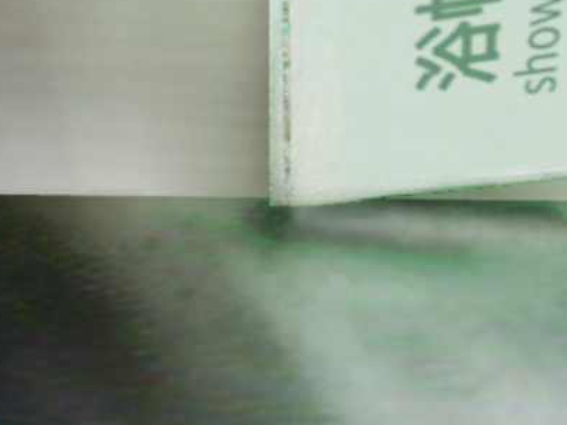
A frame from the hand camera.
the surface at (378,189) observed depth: 211 millimetres.
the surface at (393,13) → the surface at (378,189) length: 41 millimetres.
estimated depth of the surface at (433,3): 180 millimetres.
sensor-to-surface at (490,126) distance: 197 millimetres.
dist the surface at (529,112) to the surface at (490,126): 8 millimetres.
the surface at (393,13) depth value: 183 millimetres.
